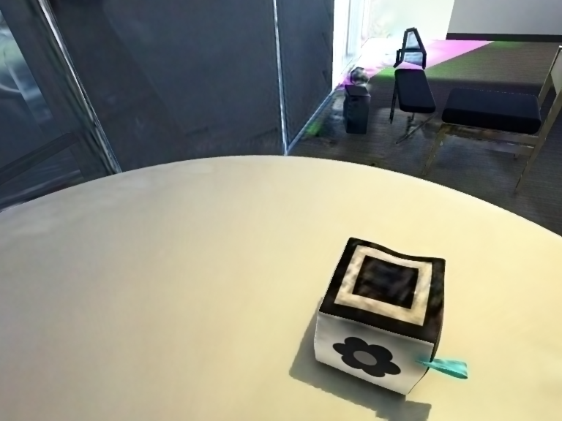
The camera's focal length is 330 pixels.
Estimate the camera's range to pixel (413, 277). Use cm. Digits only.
23.8

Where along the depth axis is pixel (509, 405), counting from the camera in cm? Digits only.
24.6

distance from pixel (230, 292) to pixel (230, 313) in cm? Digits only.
2.5

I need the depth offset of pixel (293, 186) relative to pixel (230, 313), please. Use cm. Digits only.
16.2

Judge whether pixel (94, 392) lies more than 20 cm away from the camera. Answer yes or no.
Yes.

